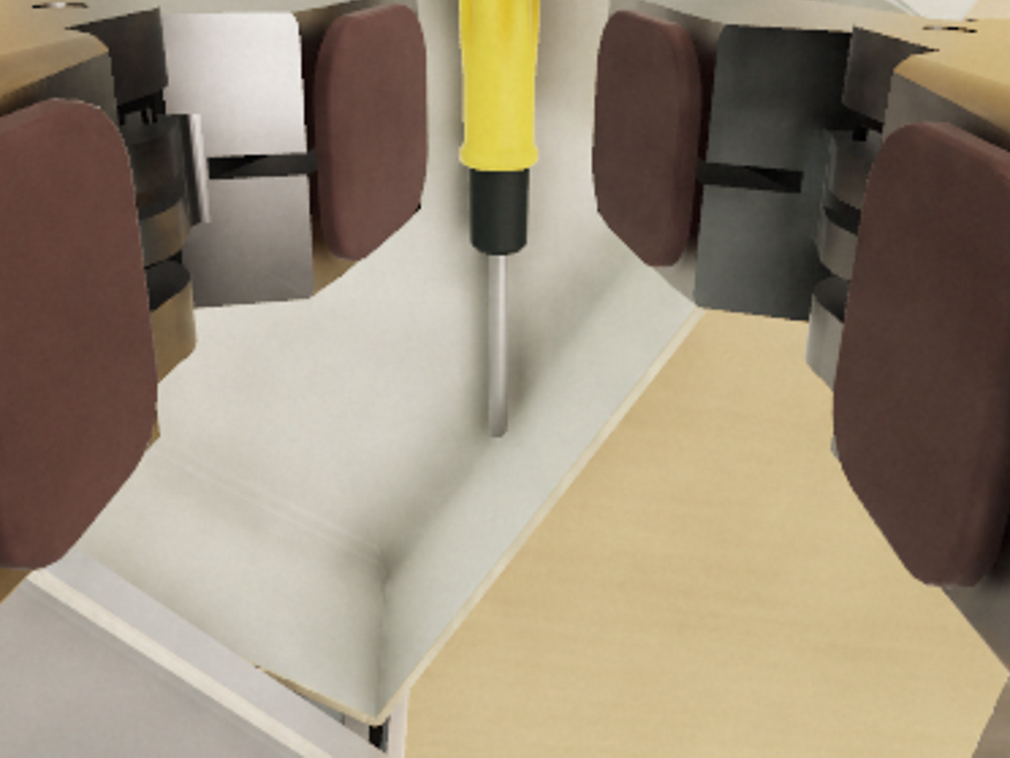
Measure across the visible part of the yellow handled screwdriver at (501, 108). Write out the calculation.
True span ≈ 1.7 cm
Endpoints: (464, 108), (534, 108)
Span in the image = 534 - 464 = 70 px
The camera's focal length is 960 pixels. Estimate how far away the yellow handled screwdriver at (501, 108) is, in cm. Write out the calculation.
Distance = focal length × true span / span in the image = 960 × 1.7 / 70 = 23.3 cm
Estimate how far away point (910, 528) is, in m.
0.066
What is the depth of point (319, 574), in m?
0.277
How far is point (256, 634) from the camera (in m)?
0.244
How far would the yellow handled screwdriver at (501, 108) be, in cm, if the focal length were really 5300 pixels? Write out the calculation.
Distance = focal length × true span / span in the image = 5300 × 1.7 / 70 = 128.7 cm
